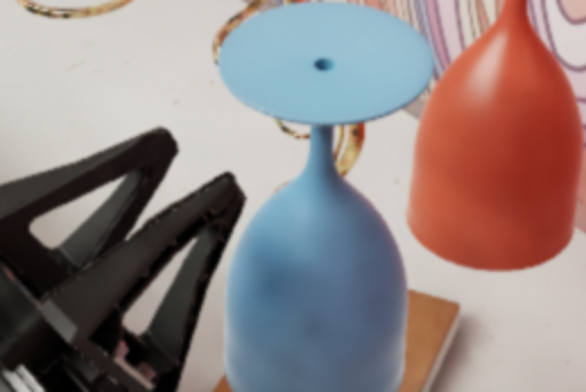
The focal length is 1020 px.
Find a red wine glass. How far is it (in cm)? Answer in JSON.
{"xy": [516, 171], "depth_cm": 45.4}
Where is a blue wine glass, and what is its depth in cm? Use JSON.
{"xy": [326, 295], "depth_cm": 39.6}
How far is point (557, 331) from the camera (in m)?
0.692
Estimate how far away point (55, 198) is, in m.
0.347
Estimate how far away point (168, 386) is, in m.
0.348
